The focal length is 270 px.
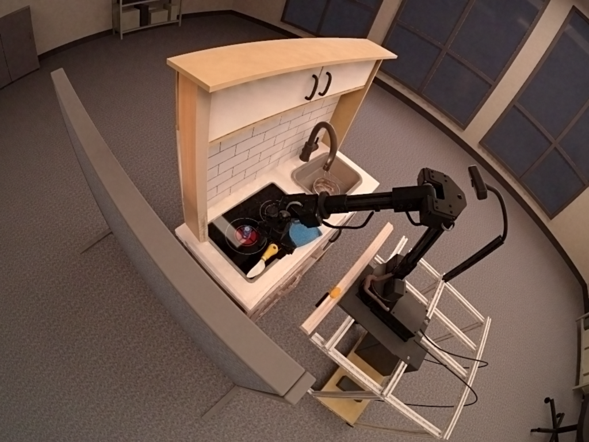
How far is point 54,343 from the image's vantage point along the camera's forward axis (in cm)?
78.0

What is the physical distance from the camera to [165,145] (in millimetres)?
1629

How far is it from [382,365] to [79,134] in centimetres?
129.6

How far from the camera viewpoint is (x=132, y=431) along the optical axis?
708 millimetres

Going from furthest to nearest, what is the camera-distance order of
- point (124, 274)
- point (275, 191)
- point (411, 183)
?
point (411, 183), point (124, 274), point (275, 191)

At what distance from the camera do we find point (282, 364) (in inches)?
10.87

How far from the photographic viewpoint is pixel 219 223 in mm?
668

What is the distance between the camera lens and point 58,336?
80.8 cm

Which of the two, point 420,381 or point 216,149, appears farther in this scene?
point 420,381

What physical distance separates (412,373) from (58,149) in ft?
9.005

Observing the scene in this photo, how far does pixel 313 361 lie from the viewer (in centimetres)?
111.6

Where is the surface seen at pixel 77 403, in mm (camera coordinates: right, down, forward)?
(-947, 796, 677)

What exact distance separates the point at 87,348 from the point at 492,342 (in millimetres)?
2450

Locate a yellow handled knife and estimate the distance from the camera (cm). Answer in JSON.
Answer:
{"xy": [256, 271], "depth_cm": 61.4}

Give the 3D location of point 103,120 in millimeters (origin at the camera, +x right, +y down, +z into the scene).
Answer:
(-1521, -798, 1620)

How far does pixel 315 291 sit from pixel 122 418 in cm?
113.1

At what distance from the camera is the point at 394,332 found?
608 millimetres

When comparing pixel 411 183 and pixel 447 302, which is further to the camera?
pixel 411 183
